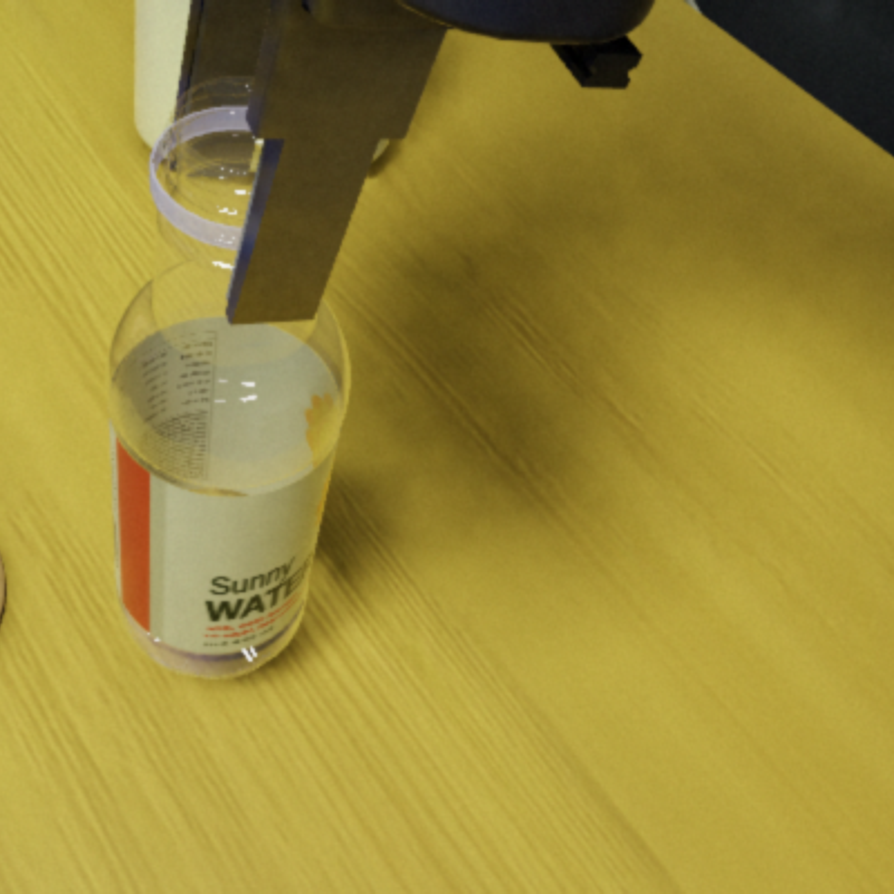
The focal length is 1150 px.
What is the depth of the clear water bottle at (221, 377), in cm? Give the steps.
Actual size ≈ 6.0 cm
Opposite edges: (105, 377), (350, 377)
Size in the image = 350 − 105 = 245 px
Depth = focal length × actual size ÷ size in the image = 1150 × 6.0 ÷ 245 = 28.2 cm
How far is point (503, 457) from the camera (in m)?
0.475
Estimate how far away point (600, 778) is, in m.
0.391
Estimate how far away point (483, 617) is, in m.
0.426
